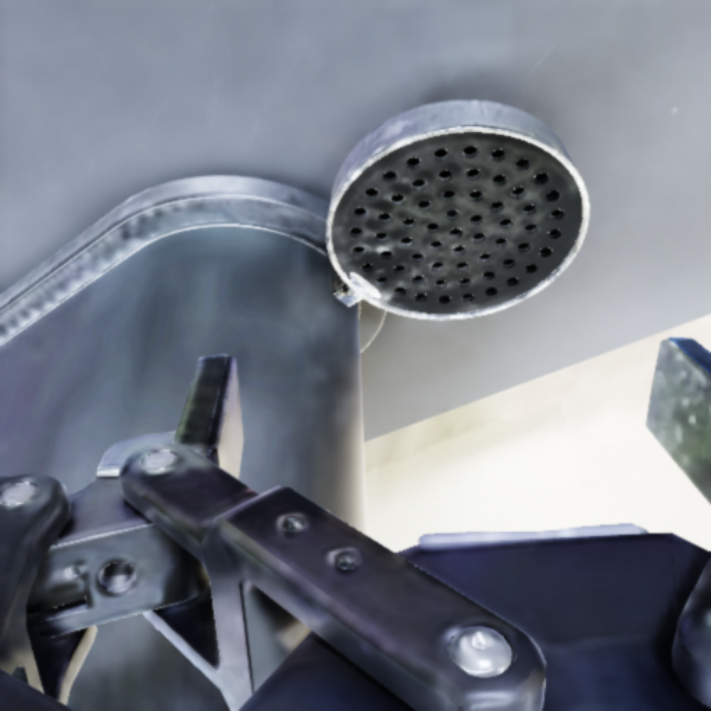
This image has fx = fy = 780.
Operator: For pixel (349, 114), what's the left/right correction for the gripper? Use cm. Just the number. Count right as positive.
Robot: -1.2
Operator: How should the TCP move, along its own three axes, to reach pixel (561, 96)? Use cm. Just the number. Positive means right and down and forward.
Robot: [+6.0, -4.4, +11.9]
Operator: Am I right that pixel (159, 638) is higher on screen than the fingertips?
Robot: no
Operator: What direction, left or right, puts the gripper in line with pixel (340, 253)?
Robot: left
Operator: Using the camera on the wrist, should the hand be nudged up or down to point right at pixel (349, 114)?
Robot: up
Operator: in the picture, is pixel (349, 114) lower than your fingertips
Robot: no
